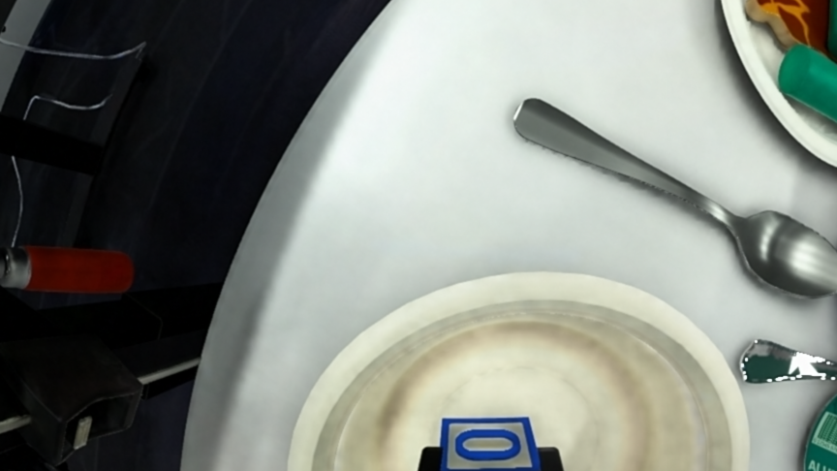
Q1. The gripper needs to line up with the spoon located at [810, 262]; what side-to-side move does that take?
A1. 6.2 in right.

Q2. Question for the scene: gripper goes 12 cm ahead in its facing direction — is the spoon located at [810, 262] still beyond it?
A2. Nope.

